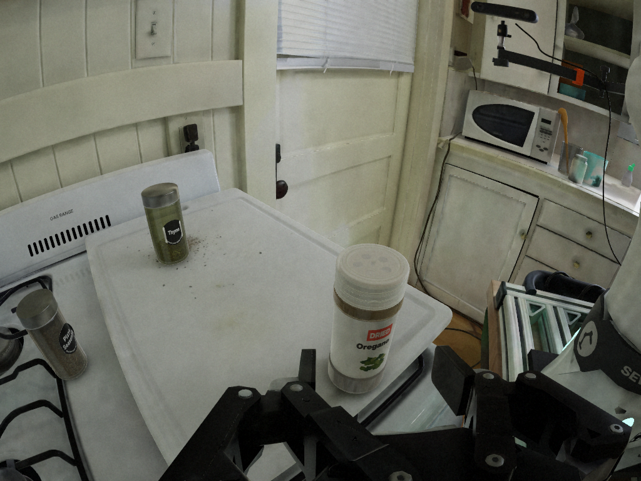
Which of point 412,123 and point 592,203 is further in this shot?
point 412,123

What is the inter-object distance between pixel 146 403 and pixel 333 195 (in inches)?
41.83

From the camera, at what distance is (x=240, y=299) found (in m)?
0.31

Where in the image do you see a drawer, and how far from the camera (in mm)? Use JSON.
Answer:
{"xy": [558, 253], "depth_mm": 1141}

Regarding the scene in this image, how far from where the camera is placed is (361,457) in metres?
0.06

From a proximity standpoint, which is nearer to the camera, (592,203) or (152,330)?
(152,330)

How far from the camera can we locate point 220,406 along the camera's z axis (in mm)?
91

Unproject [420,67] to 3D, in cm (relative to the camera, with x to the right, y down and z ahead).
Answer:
(43.7, -75.3, 119.9)

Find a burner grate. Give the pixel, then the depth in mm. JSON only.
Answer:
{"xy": [7, 378], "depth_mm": 193}

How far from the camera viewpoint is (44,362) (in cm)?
22.5

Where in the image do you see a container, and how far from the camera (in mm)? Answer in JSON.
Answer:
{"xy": [375, 277], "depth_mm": 171}

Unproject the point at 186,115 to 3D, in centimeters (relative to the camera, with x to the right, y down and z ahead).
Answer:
(-26.5, -24.6, 55.7)

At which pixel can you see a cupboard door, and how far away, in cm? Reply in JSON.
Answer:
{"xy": [481, 224], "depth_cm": 140.3}

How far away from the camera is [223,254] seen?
1.248ft

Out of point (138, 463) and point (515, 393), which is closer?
point (515, 393)

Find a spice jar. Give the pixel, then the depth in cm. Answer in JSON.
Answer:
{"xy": [366, 339], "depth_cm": 18.8}

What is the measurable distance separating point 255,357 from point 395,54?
1223 mm

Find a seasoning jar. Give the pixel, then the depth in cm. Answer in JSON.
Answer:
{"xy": [70, 362], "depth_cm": 23.0}

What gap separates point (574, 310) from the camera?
405 millimetres

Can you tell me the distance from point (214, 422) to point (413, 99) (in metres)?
1.46

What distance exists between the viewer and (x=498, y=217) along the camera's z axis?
1322 millimetres

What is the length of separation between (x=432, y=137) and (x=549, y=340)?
116.1cm

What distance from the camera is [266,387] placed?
224 mm
